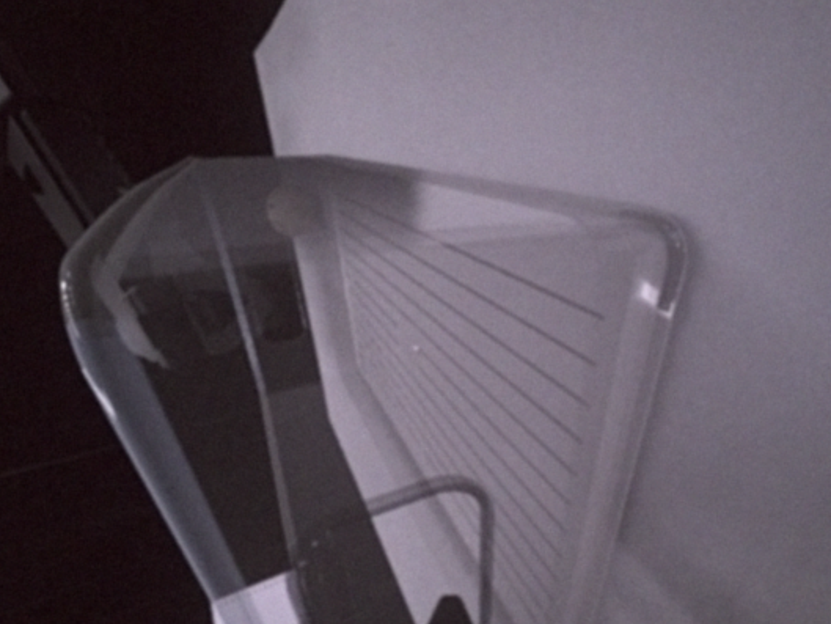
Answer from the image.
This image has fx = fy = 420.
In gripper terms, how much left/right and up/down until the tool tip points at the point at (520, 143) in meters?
right 0.015; up 0.106

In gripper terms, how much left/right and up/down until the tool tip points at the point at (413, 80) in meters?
left 0.013; up 0.137

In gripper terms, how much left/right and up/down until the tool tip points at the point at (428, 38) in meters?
left 0.007; up 0.143

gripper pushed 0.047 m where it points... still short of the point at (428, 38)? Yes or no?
yes

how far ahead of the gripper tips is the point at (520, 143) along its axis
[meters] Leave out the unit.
0.027

